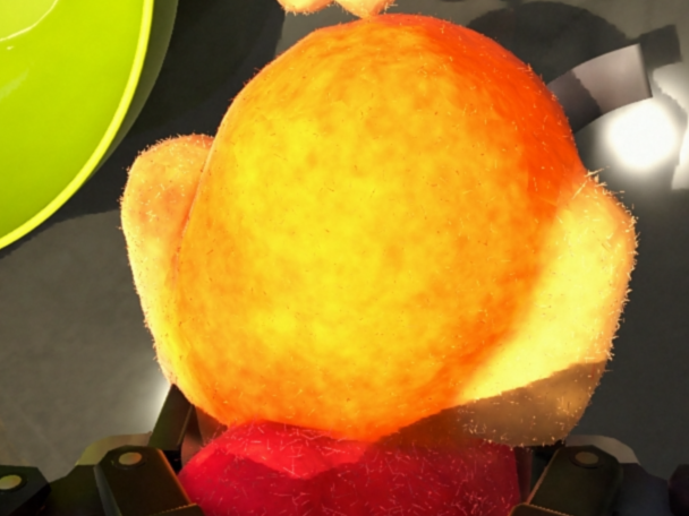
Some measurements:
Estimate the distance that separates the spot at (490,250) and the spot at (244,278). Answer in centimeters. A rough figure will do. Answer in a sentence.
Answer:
The distance from the spot at (490,250) to the spot at (244,278) is 4 cm.
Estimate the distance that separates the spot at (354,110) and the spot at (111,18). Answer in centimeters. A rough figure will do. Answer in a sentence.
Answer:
The distance from the spot at (354,110) to the spot at (111,18) is 19 cm.
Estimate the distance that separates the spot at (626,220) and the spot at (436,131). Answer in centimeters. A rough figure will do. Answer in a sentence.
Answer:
The distance from the spot at (626,220) to the spot at (436,131) is 4 cm.
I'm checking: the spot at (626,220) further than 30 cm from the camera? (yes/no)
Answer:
no
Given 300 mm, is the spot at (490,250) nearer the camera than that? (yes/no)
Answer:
yes
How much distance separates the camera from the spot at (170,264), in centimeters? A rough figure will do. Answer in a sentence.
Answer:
In camera coordinates, the spot at (170,264) has a depth of 17 cm.
